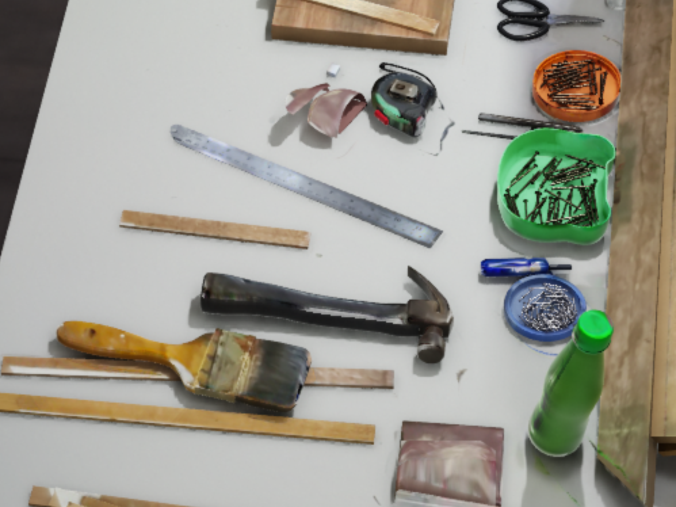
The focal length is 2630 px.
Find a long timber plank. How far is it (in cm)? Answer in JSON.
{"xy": [641, 233], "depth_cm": 266.6}
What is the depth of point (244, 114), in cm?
286.1
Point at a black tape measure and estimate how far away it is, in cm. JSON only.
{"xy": [394, 98], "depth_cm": 282.6}
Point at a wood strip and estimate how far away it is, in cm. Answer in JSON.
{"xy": [343, 4], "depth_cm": 292.5}
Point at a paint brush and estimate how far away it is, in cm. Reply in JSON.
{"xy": [271, 387], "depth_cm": 258.4}
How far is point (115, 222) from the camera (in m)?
2.765
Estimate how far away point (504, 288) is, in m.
2.684
